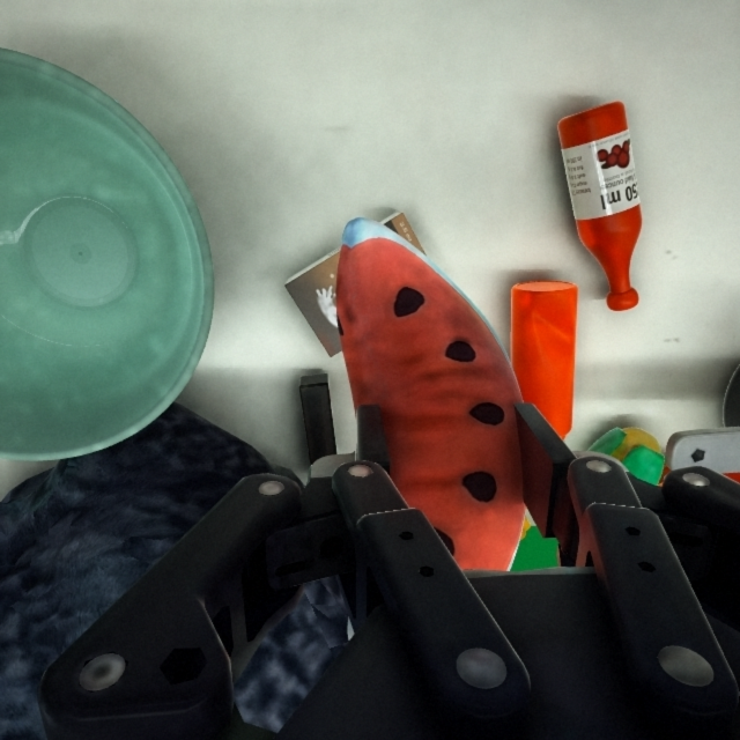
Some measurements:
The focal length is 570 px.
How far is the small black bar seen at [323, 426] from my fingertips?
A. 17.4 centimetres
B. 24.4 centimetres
A
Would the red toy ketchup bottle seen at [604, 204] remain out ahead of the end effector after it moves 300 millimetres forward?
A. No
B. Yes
A
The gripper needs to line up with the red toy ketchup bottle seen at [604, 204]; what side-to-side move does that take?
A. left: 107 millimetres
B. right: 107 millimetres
B
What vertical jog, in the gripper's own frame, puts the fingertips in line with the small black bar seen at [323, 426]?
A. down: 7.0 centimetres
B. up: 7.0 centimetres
A
